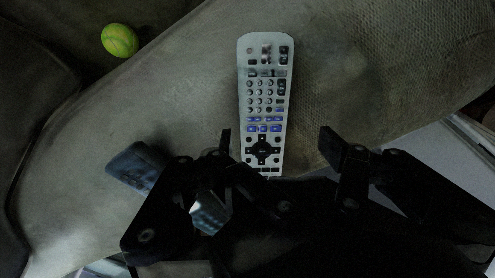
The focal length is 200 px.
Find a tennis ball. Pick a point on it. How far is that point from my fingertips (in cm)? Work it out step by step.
Where the fingertips would meet: pixel (274, 134), depth ~ 17.6 cm
Tennis ball: pixel (112, 33), depth ~ 35.9 cm
Forward = object depth - fingertip depth = 35.9 - 17.6 = 18.3 cm
Right of the fingertips ~ -26.8 cm
Down from the fingertips ~ -17.3 cm
Total distance = sqrt(forward**2 + right**2 + down**2) = sqrt(18.3**2 + (-26.8)**2 + (-17.3)**2) = 36.8 cm
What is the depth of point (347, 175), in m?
0.092
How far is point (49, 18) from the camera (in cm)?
38.2
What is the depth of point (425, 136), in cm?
32.0
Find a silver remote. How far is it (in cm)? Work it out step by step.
Location: (259, 93)
Edge pixels: (238, 105), (289, 105)
Size in pixels = 289 - 238 = 51 px
Real size ~ 4.9 cm
Distance from the camera = focal length * real size / size in pixels = 200 * 4.9 / 51 = 19.2 cm
